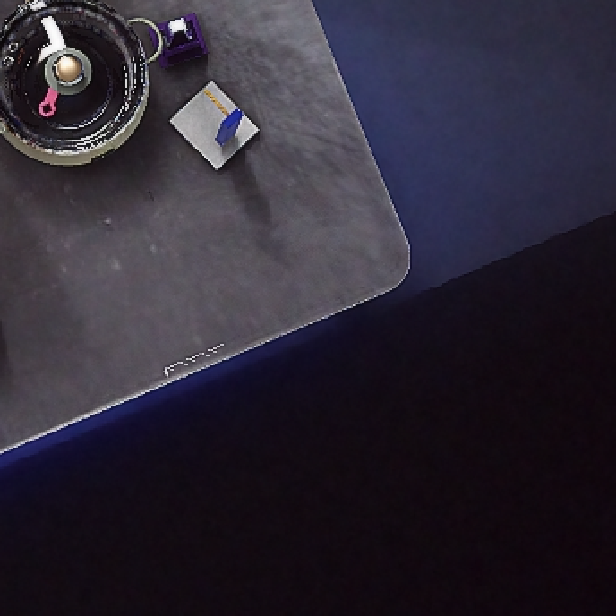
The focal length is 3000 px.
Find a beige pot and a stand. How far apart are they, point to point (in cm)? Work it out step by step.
Beige pot: at (61, 156), depth: about 449.4 cm
Stand: at (221, 131), depth: about 446.8 cm
Difference in the image plane: about 24.0 cm
Depth difference = 449.4 - 446.8 = 2.6 cm
Straight-line distance = sqrt(difference in the image plane^2 + depth difference^2) = sqrt(24.0^2 + 2.6^2) = 24.1 cm
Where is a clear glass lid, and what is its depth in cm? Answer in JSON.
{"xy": [61, 95], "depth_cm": 445.2}
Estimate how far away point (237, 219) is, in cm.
460.1
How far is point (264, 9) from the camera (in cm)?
462.8
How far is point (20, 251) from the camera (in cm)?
459.4
